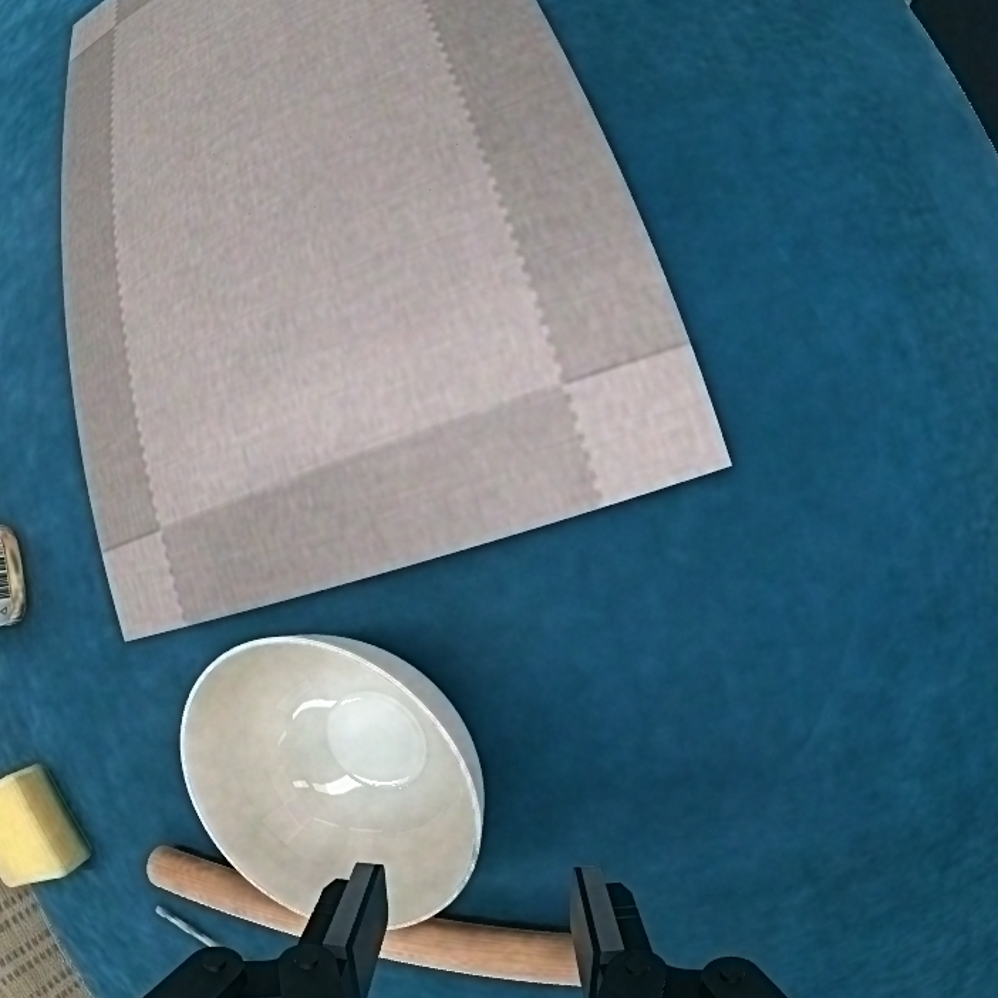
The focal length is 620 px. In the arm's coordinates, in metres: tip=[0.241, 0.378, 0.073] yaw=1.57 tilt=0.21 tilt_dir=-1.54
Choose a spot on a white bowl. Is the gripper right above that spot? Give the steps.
White bowl: pixel (322, 752)
Spot straight below the gripper: (537, 752)
Offset right in the picture ~ -0.093 m
Offset up in the picture ~ -0.009 m
Picture right, in the arm's axes = (cos(yaw), sin(yaw)) = (cos(1.57), sin(1.57)) = (0.001, 1.000)
Picture up, in the arm's axes = (-sin(yaw), cos(yaw)) = (-1.000, 0.001)
Move = offset right * picture right + offset up * picture up = -0.093 * (0.001, 1.000) + (-0.009) * (-1.000, 0.001) = (0.009, -0.093) m
New position = tip + move = (0.241, 0.378) + (0.009, -0.093) = (0.250, 0.285) m
Distance to move = sqrt(0.009**2 + (-0.093)**2) = 0.093 m
Lined up (within 0.02 m)? 0.093 >= 0.02, so no
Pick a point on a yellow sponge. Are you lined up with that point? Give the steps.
Yellow sponge: pixel (27, 830)
Spot straight below the gripper: (537, 752)
Offset right in the picture ~ -0.307 m
Offset up in the picture ~ -0.108 m
Picture right, in the arm's axes = (cos(yaw), sin(yaw)) = (cos(1.57), sin(1.57)) = (0.001, 1.000)
Picture up, in the arm's axes = (-sin(yaw), cos(yaw)) = (-1.000, 0.001)
Move = offset right * picture right + offset up * picture up = -0.307 * (0.001, 1.000) + (-0.108) * (-1.000, 0.001) = (0.108, -0.307) m
New position = tip + move = (0.241, 0.378) + (0.108, -0.307) = (0.349, 0.071) m
Distance to move = sqrt(0.108**2 + (-0.307)**2) = 0.325 m
Lined up (within 0.02 m)? 0.325 >= 0.02, so no
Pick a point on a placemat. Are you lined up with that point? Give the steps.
Placemat: pixel (427, 373)
Spot straight below the gripper: (537, 752)
Offset right in the picture ~ -0.043 m
Offset up in the picture ~ 0.151 m
Picture right, in the arm's axes = (cos(yaw), sin(yaw)) = (cos(1.57), sin(1.57)) = (0.001, 1.000)
Picture up, in the arm's axes = (-sin(yaw), cos(yaw)) = (-1.000, 0.001)
Move = offset right * picture right + offset up * picture up = -0.043 * (0.001, 1.000) + 0.151 * (-1.000, 0.001) = (-0.151, -0.043) m
New position = tip + move = (0.241, 0.378) + (-0.151, -0.043) = (0.090, 0.335) m
Distance to move = sqrt((-0.151)**2 + (-0.043)**2) = 0.157 m
Lined up (within 0.02 m)? 0.157 >= 0.02, so no
